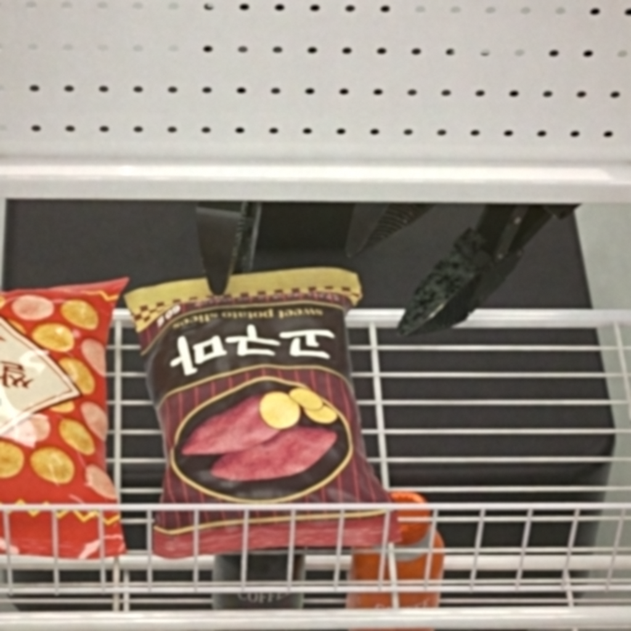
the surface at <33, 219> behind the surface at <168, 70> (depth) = 4.3ft.
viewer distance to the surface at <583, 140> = 3.9ft.
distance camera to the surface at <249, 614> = 4.7ft.
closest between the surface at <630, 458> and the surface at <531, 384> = The surface at <630, 458>.
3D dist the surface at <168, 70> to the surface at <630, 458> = 1.7ft.
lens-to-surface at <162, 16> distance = 3.7ft.
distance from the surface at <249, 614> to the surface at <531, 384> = 3.1ft.
